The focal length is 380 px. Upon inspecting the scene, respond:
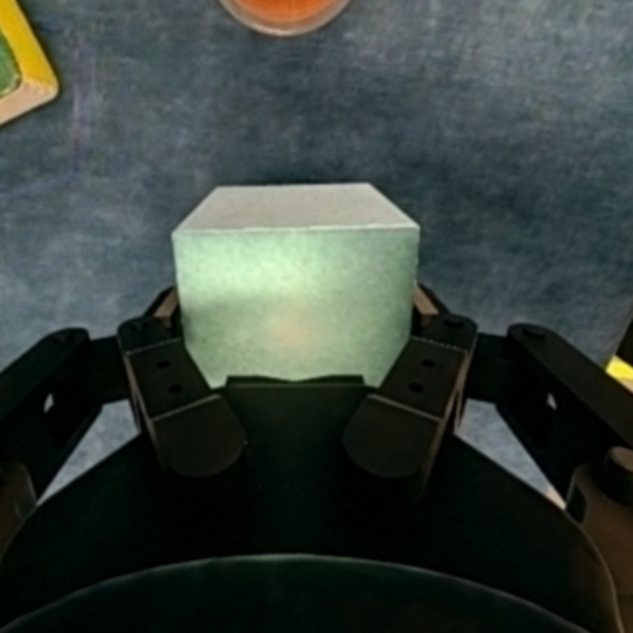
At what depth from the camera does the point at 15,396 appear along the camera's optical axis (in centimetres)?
7.9

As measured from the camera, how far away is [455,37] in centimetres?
17.8

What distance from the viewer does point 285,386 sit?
0.087 meters

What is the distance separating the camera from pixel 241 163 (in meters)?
0.201

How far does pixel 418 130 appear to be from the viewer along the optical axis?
20.0 centimetres

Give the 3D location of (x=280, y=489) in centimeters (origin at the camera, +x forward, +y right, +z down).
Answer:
(6.5, -0.6, 2.5)

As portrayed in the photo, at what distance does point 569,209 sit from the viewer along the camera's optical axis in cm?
22.8

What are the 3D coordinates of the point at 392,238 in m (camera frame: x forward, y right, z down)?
(0.108, 0.021, -0.025)

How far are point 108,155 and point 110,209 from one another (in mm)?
32

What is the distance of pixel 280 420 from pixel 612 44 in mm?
250

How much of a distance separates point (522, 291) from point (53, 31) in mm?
307

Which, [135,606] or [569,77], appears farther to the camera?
[569,77]

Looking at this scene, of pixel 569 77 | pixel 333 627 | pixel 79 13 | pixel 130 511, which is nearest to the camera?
pixel 333 627

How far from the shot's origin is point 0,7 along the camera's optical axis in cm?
14.0

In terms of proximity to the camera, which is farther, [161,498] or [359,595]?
[161,498]

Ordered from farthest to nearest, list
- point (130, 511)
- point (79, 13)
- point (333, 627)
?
point (79, 13) > point (130, 511) > point (333, 627)

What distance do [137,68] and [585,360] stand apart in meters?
0.224

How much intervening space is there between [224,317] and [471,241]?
17.4 centimetres

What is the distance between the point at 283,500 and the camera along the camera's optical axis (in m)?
0.064

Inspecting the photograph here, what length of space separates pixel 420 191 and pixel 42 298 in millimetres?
245

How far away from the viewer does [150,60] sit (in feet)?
0.561

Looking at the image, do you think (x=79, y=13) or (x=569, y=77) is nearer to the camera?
(x=79, y=13)

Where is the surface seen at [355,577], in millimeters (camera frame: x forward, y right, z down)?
(29, 2, 16)
